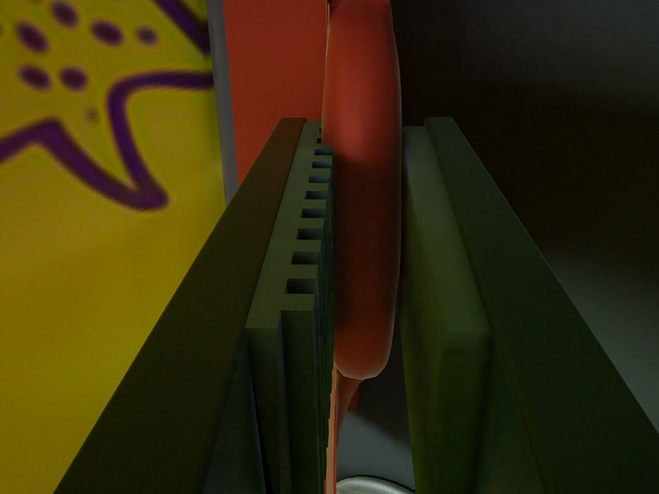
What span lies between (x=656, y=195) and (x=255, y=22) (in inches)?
3.41

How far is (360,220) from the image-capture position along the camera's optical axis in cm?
7.1

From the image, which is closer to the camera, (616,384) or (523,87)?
(616,384)

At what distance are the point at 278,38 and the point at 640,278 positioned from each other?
8.9 centimetres

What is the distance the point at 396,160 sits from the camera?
70 millimetres

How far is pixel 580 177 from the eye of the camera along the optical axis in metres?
0.131

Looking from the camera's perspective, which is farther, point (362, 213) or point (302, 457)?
point (362, 213)

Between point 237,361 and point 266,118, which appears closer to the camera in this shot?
point 237,361

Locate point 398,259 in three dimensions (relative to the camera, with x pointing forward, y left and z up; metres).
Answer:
(0.077, -0.009, -0.002)

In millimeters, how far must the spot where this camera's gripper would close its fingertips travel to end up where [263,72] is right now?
57

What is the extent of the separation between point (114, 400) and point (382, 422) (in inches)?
7.11

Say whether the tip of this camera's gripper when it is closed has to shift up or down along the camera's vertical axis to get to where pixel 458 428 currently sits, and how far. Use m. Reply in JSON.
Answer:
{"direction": "down", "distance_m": 0.017}

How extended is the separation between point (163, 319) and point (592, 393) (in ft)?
0.082

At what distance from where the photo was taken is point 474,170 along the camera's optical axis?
61 millimetres

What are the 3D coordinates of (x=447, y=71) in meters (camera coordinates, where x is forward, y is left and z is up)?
(0.142, -0.027, 0.041)

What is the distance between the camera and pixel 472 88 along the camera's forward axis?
14.0cm

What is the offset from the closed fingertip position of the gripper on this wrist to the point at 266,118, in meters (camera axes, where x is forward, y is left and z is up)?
(0.048, 0.018, 0.022)

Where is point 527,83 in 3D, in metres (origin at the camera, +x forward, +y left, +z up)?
(0.131, -0.042, 0.035)

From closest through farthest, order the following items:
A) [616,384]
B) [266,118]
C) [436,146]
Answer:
[616,384], [436,146], [266,118]

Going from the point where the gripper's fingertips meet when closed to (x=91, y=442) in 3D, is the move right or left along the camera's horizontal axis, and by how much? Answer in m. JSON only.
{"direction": "left", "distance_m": 0.016}

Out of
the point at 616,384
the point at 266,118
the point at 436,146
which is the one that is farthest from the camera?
the point at 266,118

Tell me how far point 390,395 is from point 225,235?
0.515 ft

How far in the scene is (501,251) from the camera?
4.6cm

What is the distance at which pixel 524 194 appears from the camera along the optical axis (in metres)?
0.140

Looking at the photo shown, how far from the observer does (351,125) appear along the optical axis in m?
0.066

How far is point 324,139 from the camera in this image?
0.070 m

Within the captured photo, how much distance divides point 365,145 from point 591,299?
94 mm
